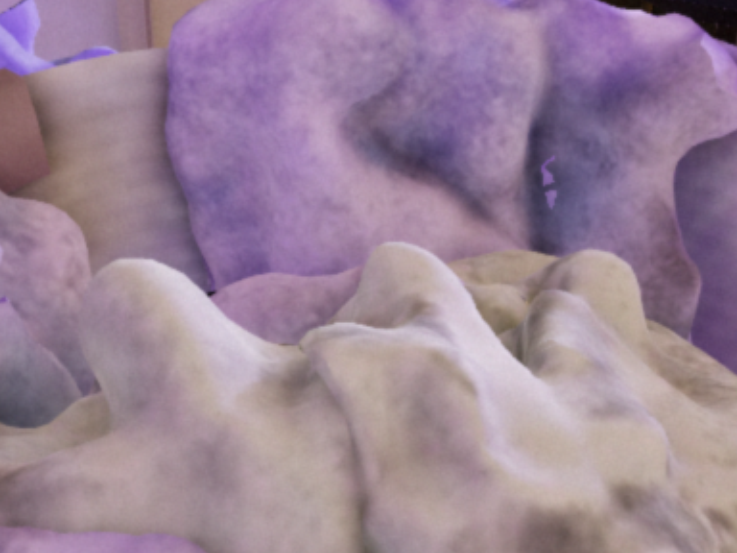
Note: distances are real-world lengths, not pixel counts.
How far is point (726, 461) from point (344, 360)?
0.369ft

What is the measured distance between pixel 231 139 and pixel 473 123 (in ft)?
0.28

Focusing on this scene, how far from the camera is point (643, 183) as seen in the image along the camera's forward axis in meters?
0.53

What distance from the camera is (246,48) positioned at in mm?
520

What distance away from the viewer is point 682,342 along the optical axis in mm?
465

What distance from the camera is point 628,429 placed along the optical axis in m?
0.35

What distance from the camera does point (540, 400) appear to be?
1.157 ft

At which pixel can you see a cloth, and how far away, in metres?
(331,465), 0.329 metres

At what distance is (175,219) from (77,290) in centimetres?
7.8

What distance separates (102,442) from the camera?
334mm

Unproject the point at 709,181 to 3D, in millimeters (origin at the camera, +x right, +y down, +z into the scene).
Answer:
(129, -37, 556)

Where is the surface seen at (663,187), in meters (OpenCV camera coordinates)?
(0.106, -0.033, 0.531)

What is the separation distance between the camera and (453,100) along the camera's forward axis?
0.54 meters

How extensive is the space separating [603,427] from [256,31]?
227 mm

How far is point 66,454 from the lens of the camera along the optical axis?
333 mm
